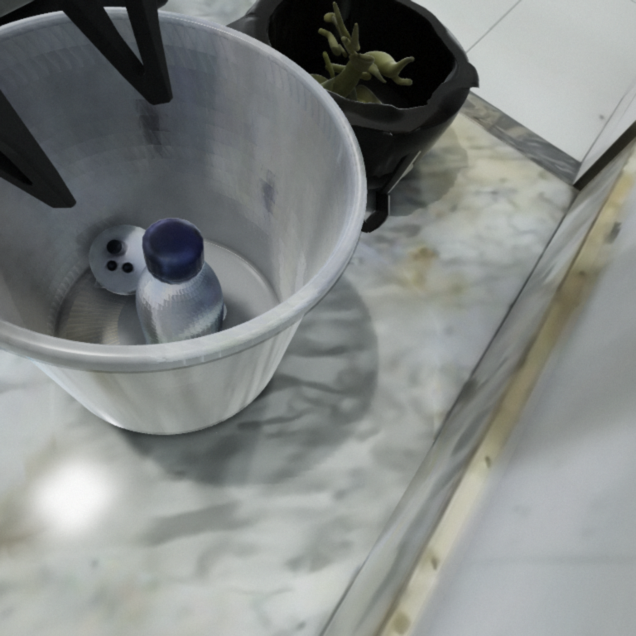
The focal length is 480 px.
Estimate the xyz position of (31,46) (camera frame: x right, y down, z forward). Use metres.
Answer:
(-0.186, -0.176, 0.311)

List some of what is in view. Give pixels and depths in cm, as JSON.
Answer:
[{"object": "green plant", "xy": [359, 68], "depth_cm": 53.4}]

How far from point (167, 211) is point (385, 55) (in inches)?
12.00

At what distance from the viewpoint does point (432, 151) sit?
0.678m

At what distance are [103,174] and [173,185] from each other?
2.54 inches

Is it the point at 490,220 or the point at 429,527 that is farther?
the point at 490,220

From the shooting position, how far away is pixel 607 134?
732 mm

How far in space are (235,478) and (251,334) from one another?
243mm

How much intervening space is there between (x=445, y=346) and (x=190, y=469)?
30.0 cm

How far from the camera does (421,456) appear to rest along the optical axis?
1.569 feet

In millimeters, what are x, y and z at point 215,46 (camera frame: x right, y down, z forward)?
(-73, -195, 345)

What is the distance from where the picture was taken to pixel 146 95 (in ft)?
0.773

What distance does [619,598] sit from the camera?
0.611 feet

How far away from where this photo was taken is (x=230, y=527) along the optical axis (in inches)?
16.40

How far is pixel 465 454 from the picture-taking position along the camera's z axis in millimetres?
376

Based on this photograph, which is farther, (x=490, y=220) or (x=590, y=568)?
(x=490, y=220)

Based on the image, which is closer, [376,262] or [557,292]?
[557,292]

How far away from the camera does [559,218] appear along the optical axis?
0.668m
